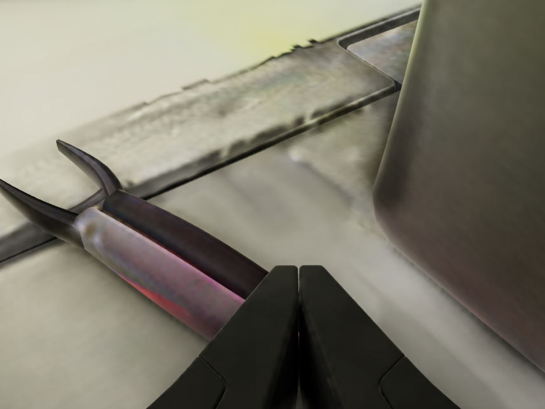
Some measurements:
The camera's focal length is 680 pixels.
Depth to the thread snips at pixel (144, 235), please.
(1) 54.9 cm
(2) 14.6 cm
(3) 28.3 cm
-> 2
Is the point at (427, 146) further back in the scene than the point at (512, 13)?
(1) No
(2) Yes
-> 2
From where the camera sits, does the point at (352, 204) lie nearer than the point at (478, 161)?
(1) Yes
(2) No
-> 2
What's the distance from my viewpoint to the point at (470, 194)?
(1) 12.3 cm
(2) 23.3 cm
-> 1
Quick sanity check: the point at (164, 212) more than 9 cm out from the camera?
(1) Yes
(2) No
-> 1
